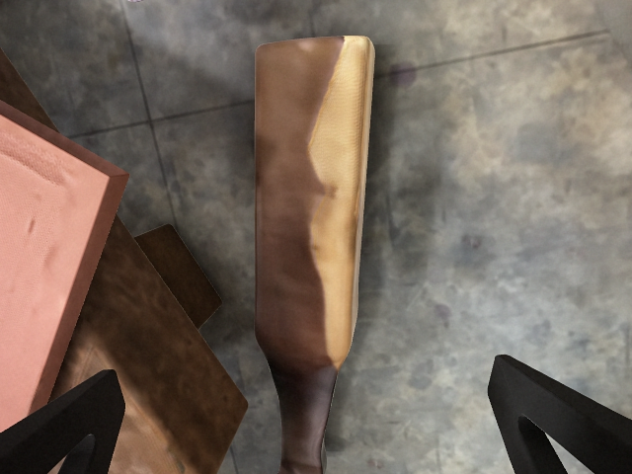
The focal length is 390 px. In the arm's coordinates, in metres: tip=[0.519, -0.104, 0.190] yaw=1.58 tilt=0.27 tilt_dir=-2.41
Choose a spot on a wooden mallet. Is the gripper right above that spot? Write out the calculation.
Wooden mallet: at (313, 225)
Going straight down, the gripper lands at: (344, 250)
Offset right in the image ≈ -0.018 m
Offset up in the image ≈ 0.014 m
Image right, in the arm's axes = (cos(yaw), sin(yaw)) = (cos(1.58), sin(1.58)) = (-0.009, 1.000)
Image up, in the arm's axes = (-sin(yaw), cos(yaw)) = (-1.000, -0.009)
Move = offset right · image right + offset up · image up = -0.018 · (-0.009, 1.000) + 0.014 · (-1.000, -0.009) = (-0.014, -0.018) m
New position = tip + move = (0.519, -0.104) + (-0.014, -0.018) = (0.505, -0.122) m
Distance to move = √((-0.014)² + (-0.018)²) = 0.023 m
Lined up (within 0.02 m)? 0.023 ≥ 0.02, so no
